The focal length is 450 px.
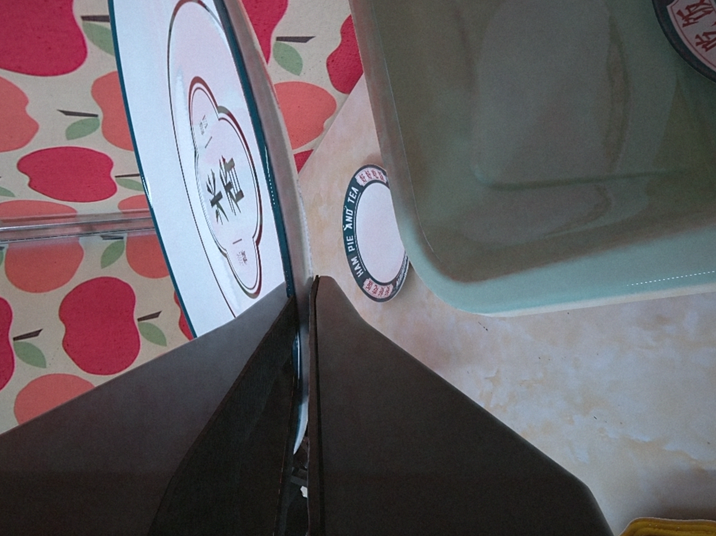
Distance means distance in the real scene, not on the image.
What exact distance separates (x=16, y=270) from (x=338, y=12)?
0.72 metres

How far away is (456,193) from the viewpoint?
0.20 metres

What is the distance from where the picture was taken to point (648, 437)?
0.31m

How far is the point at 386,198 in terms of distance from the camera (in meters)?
0.57

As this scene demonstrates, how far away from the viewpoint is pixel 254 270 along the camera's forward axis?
0.15 meters

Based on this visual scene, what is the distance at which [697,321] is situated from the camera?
27.8 cm

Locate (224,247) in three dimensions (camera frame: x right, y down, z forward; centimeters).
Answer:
(-5.3, -0.8, 17.6)

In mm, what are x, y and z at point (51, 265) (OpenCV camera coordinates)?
(-573, -5, 820)

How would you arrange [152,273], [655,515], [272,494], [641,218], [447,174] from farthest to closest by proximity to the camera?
[152,273]
[655,515]
[641,218]
[447,174]
[272,494]

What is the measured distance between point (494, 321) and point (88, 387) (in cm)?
72.5

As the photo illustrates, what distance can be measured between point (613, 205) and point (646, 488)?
8.58 inches

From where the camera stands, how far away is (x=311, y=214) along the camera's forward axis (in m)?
0.84

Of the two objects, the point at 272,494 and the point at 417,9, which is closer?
the point at 272,494

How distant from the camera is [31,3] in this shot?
41.6 centimetres

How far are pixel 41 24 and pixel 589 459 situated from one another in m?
0.64

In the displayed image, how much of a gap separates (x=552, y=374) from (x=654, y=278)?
12.01 inches

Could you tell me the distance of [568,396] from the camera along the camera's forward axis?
368 millimetres

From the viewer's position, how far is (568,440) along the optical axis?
374 mm

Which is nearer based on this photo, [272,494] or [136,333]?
[272,494]

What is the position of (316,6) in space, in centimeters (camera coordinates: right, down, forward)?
(-4.7, -28.7, 49.6)

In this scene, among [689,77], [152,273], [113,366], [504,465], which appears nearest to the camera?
[504,465]

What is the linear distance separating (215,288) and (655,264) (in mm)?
166
